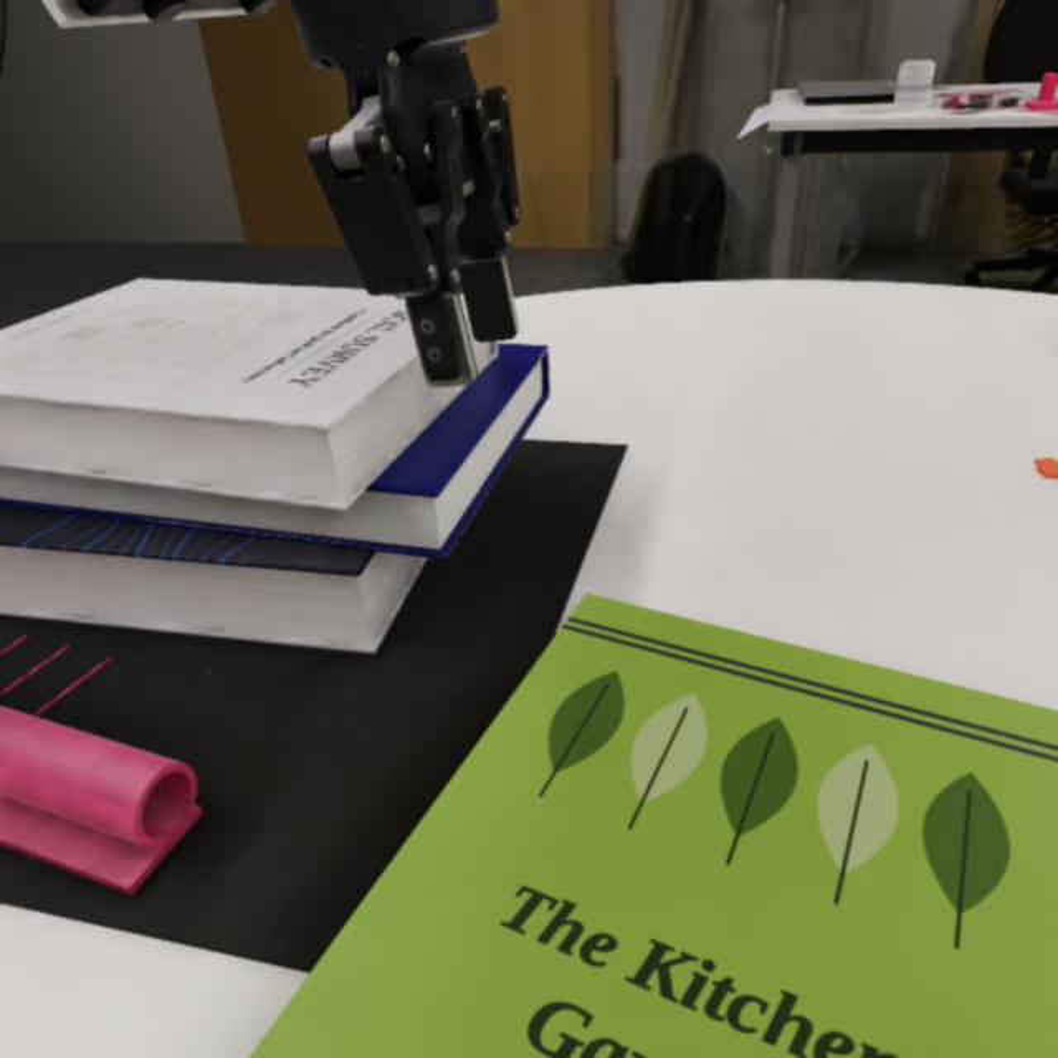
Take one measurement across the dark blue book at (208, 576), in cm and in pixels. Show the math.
Real size ~ 5.1 cm
Edge pixels: (201, 636), (214, 532)
Size in the image = sqrt((214 - 201)**2 + (636 - 532)**2) = 105 px
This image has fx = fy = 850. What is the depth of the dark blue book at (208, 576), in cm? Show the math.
Distance = focal length * real size / size in the image = 850 * 5.1 / 105 = 41.3 cm
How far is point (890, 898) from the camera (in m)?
0.22
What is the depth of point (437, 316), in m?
0.33
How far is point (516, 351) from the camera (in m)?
0.49
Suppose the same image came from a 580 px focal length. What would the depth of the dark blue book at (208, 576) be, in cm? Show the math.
Distance = focal length * real size / size in the image = 580 * 5.1 / 105 = 28.2 cm
